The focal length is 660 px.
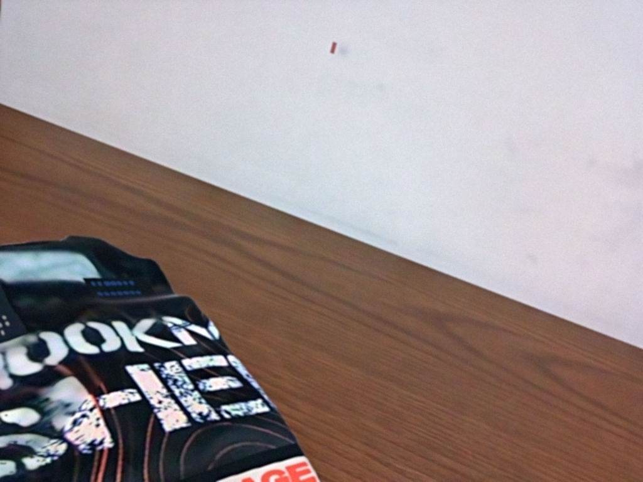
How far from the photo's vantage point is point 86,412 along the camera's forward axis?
0.289 meters

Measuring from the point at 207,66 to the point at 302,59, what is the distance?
9.6cm

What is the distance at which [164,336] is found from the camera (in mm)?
359

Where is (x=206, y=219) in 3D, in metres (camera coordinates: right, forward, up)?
(-0.102, 0.586, 0.019)

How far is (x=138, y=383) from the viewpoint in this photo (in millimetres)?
311

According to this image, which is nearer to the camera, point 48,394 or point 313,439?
point 48,394

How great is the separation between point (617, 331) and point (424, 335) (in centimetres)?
20.7

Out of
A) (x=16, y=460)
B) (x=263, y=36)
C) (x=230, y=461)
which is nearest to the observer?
(x=16, y=460)

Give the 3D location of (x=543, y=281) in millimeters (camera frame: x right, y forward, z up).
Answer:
(201, 598, -37)

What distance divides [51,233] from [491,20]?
387 mm

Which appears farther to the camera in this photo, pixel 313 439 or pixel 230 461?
pixel 313 439

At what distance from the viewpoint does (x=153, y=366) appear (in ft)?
1.078

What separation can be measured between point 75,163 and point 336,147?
24.6cm

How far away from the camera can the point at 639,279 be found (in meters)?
0.572

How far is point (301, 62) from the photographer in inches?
23.60

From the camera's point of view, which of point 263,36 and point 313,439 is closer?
point 313,439

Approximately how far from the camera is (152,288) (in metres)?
0.416

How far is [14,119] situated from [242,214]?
10.61 inches

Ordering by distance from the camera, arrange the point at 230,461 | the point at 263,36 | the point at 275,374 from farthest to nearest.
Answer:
the point at 263,36, the point at 275,374, the point at 230,461

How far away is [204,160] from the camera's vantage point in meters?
0.660

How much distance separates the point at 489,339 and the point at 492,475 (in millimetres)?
162

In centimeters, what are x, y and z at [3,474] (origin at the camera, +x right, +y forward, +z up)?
(-12.2, 25.3, -8.9)

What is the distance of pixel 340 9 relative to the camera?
1.885 ft
